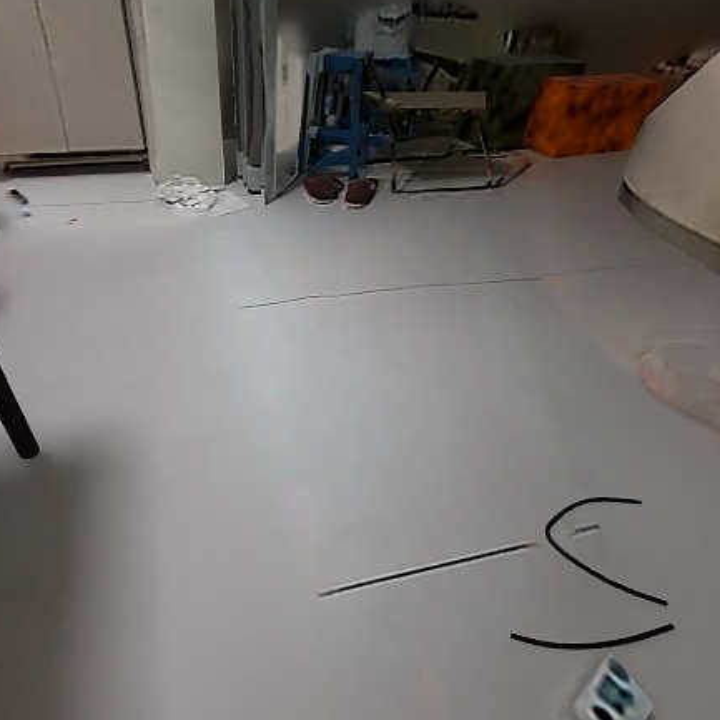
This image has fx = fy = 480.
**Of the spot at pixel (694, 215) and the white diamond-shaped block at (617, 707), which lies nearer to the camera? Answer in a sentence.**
It looks like the white diamond-shaped block at (617, 707) is nearer.

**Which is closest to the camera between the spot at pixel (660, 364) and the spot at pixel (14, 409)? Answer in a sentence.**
It's the spot at pixel (14, 409).

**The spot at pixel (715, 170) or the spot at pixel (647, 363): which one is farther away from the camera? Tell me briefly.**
Looks like the spot at pixel (647, 363).

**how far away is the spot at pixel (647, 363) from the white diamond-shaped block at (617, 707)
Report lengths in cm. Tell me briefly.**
Straight line: 90.7 centimetres.

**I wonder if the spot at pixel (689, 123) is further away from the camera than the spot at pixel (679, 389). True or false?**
false

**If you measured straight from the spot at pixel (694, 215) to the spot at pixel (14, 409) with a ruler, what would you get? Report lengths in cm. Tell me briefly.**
Estimated: 127.8 centimetres.

